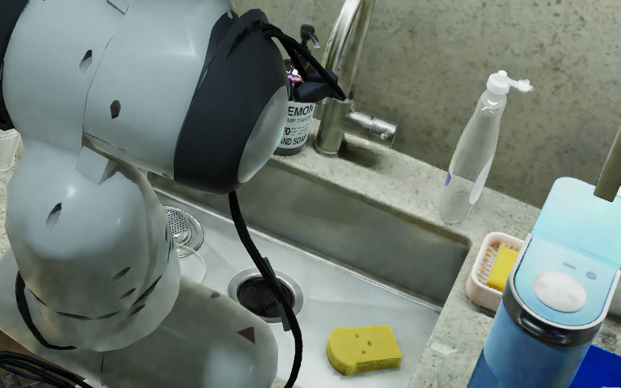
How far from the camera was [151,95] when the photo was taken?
83.0 centimetres

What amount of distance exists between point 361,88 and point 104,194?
1.224 m

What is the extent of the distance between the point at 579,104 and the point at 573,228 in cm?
39.7

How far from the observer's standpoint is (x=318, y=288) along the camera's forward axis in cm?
208.6

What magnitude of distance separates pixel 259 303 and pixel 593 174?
54.0 centimetres

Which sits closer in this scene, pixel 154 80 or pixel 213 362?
pixel 154 80

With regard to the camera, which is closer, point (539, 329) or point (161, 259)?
point (161, 259)

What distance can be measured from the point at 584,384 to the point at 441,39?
1.840 ft

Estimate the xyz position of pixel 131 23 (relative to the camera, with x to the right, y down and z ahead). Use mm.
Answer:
(-110, -105, 838)

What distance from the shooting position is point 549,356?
1.475 metres

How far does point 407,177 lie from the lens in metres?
2.072

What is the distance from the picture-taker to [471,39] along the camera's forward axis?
6.394 feet

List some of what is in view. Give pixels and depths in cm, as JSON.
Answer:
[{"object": "clear bottle", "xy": [471, 175], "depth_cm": 194.0}, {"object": "sink faucet", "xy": [334, 118], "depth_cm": 202.6}, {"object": "yellow sponge", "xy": [373, 353], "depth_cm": 197.0}]

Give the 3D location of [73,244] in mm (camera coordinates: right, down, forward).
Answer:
(-152, 32, 871)

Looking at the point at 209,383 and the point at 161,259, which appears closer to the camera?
the point at 161,259

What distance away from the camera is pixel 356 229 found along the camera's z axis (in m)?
2.069

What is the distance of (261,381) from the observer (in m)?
1.105

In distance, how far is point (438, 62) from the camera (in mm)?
1992
